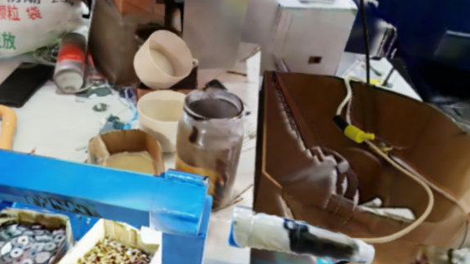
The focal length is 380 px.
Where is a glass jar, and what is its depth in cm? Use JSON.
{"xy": [206, 120], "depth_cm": 51.5}
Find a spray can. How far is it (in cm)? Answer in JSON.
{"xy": [74, 56], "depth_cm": 85.9}
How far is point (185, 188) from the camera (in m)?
0.409
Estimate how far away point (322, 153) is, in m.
1.419
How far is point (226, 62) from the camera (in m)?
1.001
